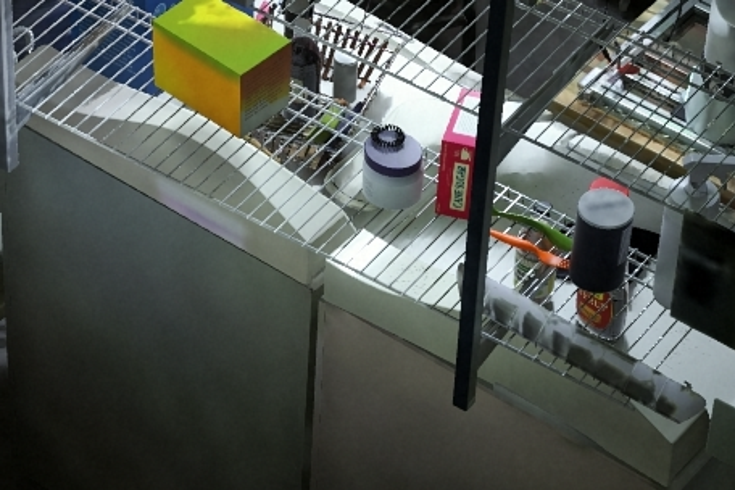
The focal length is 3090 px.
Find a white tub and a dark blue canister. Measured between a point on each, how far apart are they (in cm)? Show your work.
White tub: at (377, 192), depth ≈ 464.4 cm
Dark blue canister: at (592, 255), depth ≈ 452.3 cm
Gap across the image ≈ 33.5 cm
Depth gap = 464.4 − 452.3 = 12.1 cm
Distance = √(gap across the image² + depth gap²) = √(33.5² + 12.1²) = 35.6 cm
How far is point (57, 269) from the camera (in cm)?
540.9
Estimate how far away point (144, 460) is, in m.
5.592
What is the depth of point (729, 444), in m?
4.319
